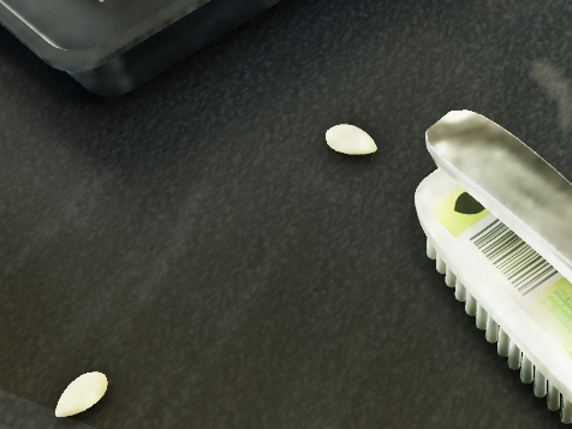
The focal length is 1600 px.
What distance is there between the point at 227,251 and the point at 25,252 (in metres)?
0.068

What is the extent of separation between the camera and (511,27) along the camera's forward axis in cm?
55.0

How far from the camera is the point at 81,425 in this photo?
483mm

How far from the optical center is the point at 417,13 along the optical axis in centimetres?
56.1

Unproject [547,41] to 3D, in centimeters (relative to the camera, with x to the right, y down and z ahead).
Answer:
(8.9, -5.9, 54.3)

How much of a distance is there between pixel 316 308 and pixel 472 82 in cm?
10.1

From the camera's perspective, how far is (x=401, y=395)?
1.538ft

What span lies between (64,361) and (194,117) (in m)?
0.101

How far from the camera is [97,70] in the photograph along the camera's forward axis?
542 mm

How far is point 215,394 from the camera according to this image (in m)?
0.481

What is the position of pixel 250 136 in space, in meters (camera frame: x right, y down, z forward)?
(-0.012, -0.026, 0.540)

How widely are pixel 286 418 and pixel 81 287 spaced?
8.6 centimetres

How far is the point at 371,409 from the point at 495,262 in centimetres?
5.7

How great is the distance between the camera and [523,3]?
1.822ft

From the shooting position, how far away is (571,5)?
55.1cm

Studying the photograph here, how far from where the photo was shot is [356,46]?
55.7cm

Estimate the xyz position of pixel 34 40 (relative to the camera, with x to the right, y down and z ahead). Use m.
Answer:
(-0.083, -0.057, 0.537)

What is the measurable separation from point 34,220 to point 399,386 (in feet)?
0.464
